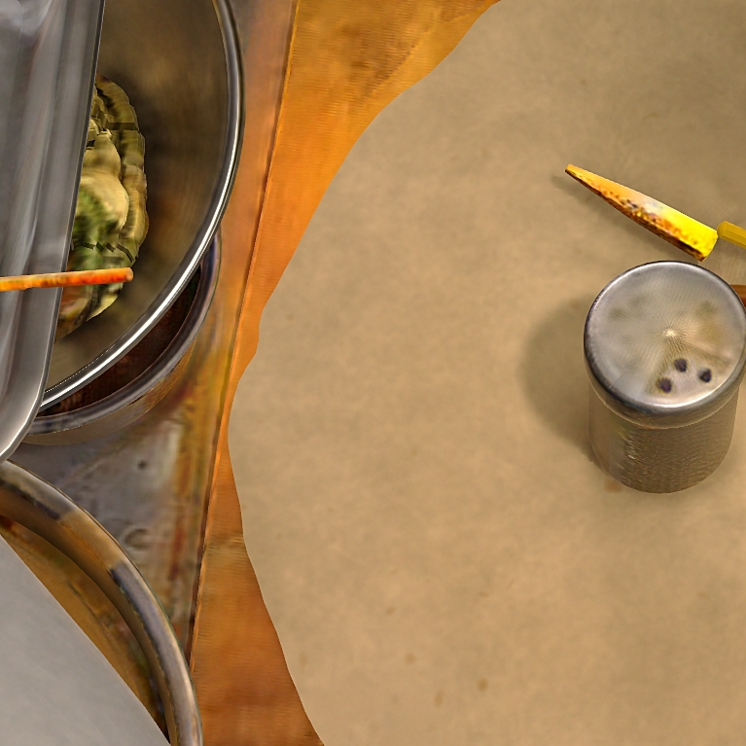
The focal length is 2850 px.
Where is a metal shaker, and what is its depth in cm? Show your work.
Pixel: (675, 376)
Edge pixels: (587, 377), (742, 377)
Size in pixels = 742 - 587 = 155 px
Real size ≈ 6.1 cm
Depth = focal length × real size / size in pixels = 2850 × 6.1 / 155 = 112.2 cm
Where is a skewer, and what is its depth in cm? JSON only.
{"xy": [104, 274], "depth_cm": 78.5}
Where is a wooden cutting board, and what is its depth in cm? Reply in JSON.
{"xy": [333, 93], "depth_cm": 127.2}
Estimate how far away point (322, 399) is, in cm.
122.5
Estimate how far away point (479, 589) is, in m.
1.198
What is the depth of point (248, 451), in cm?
121.9
